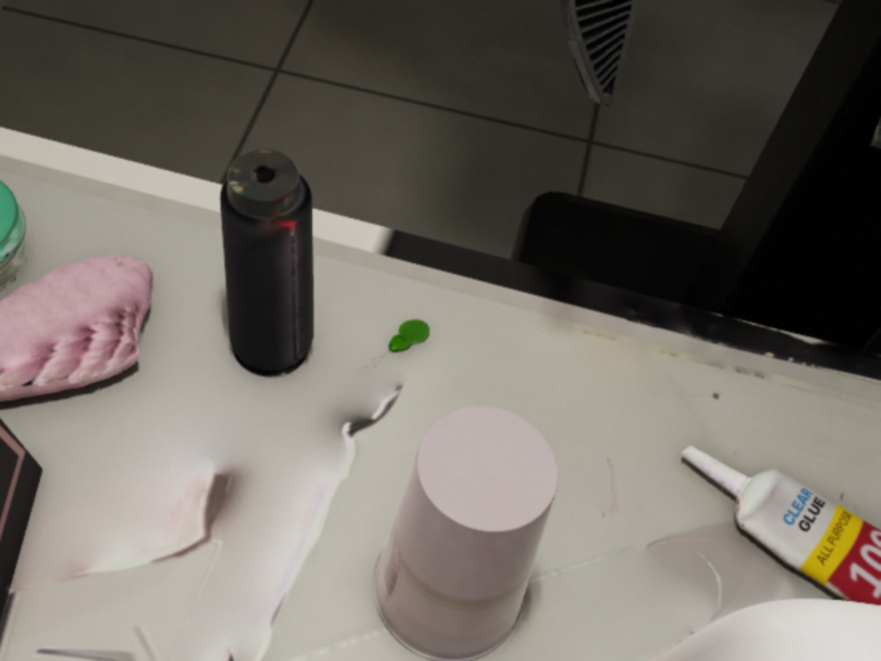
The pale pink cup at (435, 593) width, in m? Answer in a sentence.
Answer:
It's about 0.059 m across.
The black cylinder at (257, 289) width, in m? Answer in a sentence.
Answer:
It's about 0.042 m across.
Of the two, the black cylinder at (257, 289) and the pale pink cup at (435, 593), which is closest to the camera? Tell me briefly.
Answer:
Looks like the pale pink cup.
